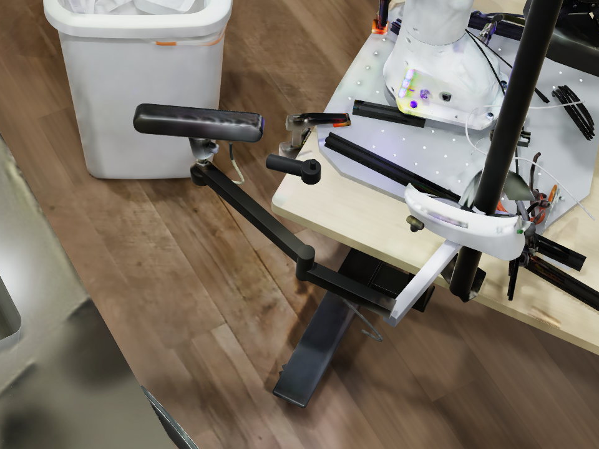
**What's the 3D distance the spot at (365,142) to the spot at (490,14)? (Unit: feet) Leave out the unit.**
1.2

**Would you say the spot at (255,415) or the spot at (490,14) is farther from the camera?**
spot at (255,415)

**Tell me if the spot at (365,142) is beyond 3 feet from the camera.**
yes

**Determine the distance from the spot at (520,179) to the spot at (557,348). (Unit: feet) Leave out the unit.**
3.6

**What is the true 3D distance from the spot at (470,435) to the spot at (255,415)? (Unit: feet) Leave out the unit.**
1.5

